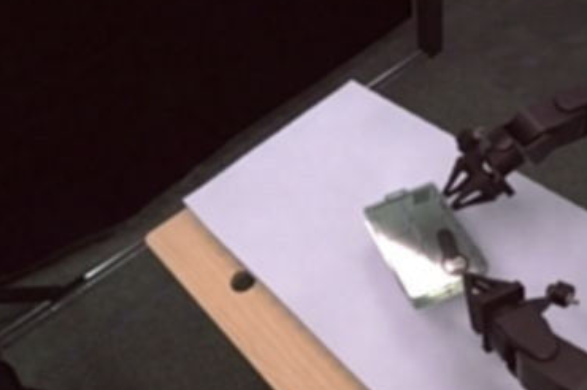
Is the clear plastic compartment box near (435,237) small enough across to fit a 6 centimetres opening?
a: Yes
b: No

b

